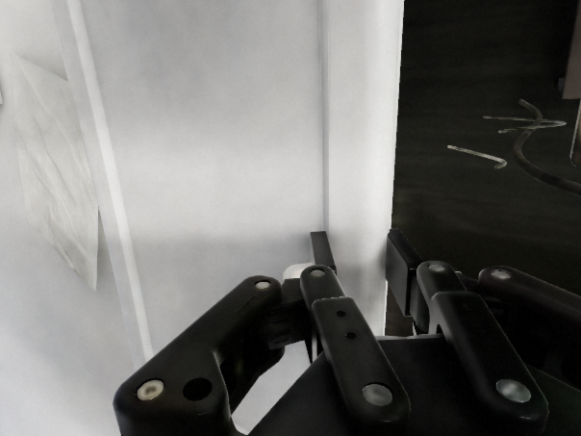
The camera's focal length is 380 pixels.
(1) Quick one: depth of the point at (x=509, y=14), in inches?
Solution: 38.4 inches.
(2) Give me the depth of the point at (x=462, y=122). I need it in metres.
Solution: 1.108 metres.
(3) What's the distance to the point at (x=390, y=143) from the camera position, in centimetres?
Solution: 14.8 centimetres.
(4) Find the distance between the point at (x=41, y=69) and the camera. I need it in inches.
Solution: 11.2 inches.
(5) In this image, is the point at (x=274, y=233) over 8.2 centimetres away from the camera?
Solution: Yes.
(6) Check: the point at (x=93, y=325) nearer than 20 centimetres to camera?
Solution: No.
